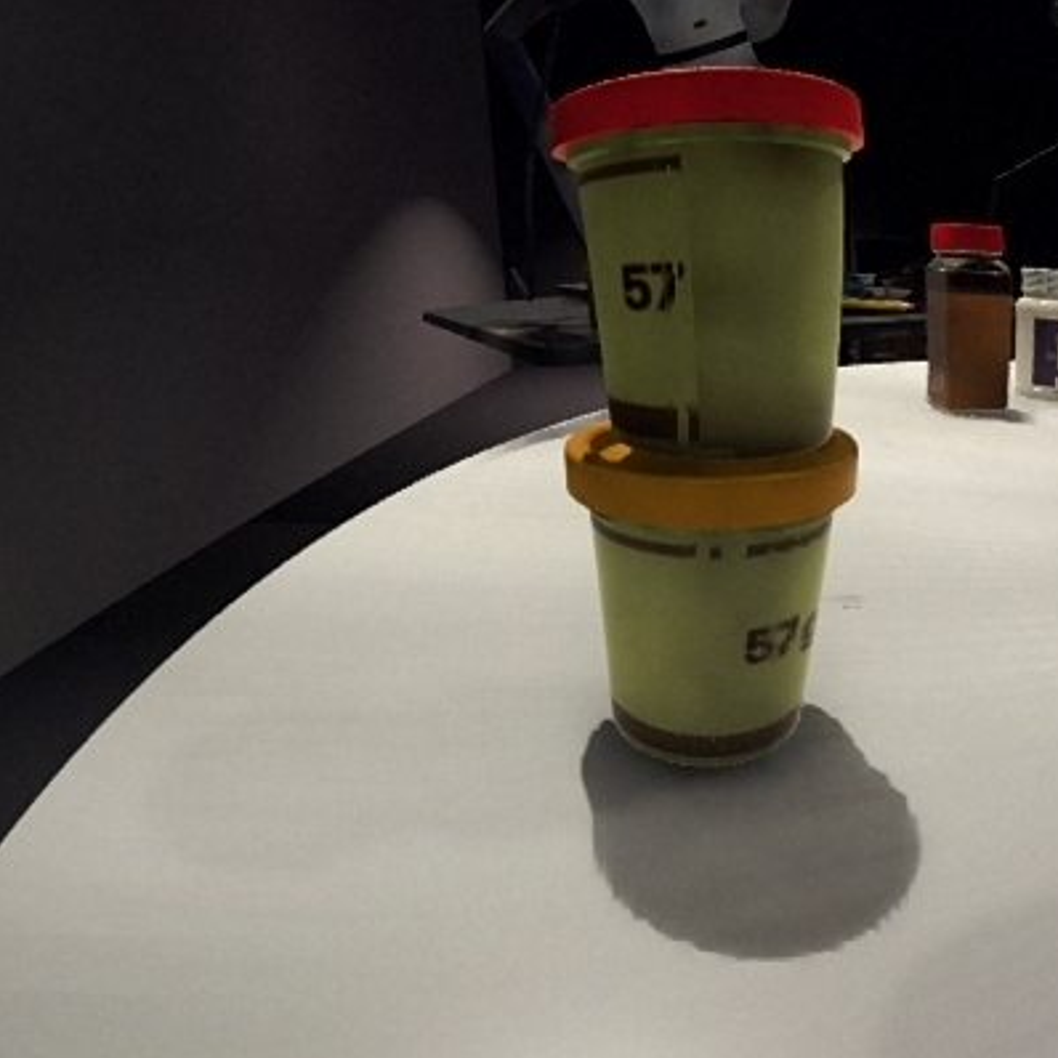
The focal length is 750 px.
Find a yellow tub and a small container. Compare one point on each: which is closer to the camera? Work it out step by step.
Yellow tub: pixel (673, 612), depth ≈ 11.3 cm
Small container: pixel (1054, 341), depth ≈ 37.2 cm
Depths: 11.3 < 37.2
Answer: yellow tub
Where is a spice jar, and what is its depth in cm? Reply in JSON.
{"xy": [963, 357], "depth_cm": 35.4}
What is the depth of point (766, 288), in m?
0.095
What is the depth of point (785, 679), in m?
0.118
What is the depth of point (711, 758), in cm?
12.1
